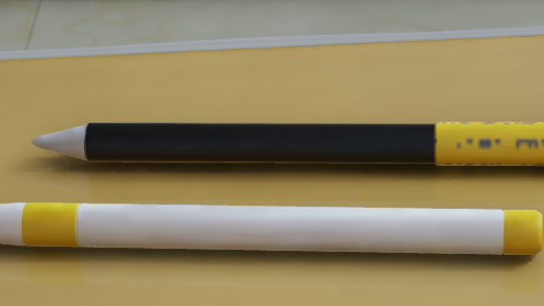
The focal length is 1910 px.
In camera coordinates, the spot at x=210, y=60 has a depth of 48.8 cm.
The spot at x=379, y=27 has a depth from the camera of 203.0 cm.
From the lens, the spot at x=252, y=269 is about 41.2 cm away.
In this image, the depth of the spot at x=479, y=23 is roughly 202.6 cm.
Looking through the camera, the spot at x=15, y=212 is about 41.8 cm away.
The straight-line distance between the spot at x=210, y=60 and the spot at x=379, y=27 is 155.1 cm.
The spot at x=522, y=304 is at a depth of 39.7 cm.
In this image, the depth of the spot at x=222, y=111 is roughly 46.7 cm.
